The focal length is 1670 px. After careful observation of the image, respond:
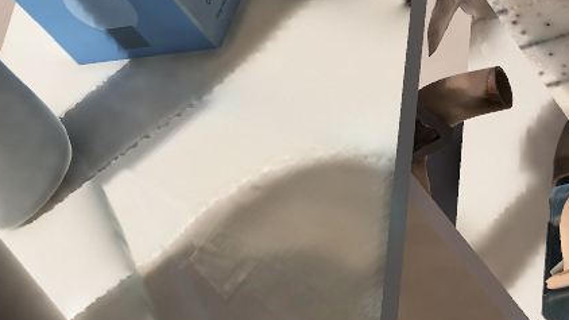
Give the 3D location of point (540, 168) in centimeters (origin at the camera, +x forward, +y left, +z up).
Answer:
(149.8, -22.9, -0.7)

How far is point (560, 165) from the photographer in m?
1.446

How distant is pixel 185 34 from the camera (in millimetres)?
886

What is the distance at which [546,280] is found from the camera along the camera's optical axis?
136.8 cm

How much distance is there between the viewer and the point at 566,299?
1318mm

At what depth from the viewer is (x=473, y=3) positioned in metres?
1.646

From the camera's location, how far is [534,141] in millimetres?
1522

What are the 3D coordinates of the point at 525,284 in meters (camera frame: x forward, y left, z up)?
(1.427, -0.206, -0.106)

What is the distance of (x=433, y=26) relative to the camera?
1718mm

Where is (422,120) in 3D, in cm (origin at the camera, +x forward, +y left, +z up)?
(134.7, -11.2, 3.2)

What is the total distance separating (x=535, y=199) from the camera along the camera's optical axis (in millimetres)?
1478

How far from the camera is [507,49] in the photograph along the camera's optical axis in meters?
1.615
